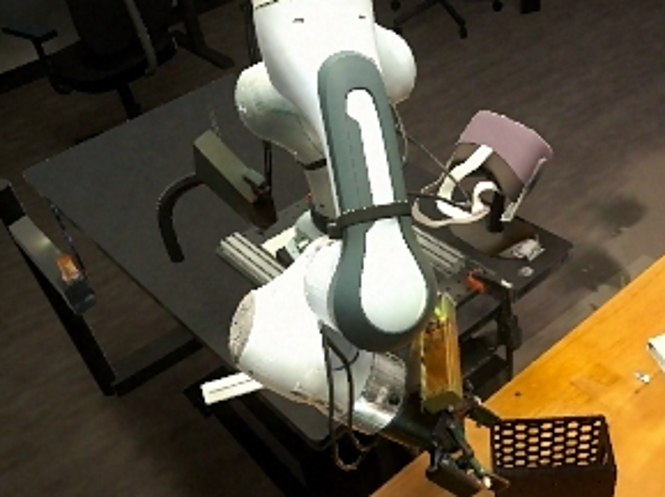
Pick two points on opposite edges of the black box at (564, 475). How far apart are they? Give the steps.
Real size ≈ 12.2 cm
Opposite edges: (504, 478), (616, 474)
Size in the image = sqrt((616 - 504)^2 + (478 - 474)^2) = 112 px
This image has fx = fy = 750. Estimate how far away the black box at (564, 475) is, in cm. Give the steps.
Depth = focal length * real size / size in the image = 750 * 12.2 / 112 = 81.7 cm
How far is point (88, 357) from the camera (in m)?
1.212
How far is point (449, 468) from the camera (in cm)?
78.0
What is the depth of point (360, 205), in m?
0.635
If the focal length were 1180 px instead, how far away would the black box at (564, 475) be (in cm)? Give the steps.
Depth = focal length * real size / size in the image = 1180 * 12.2 / 112 = 128.5 cm
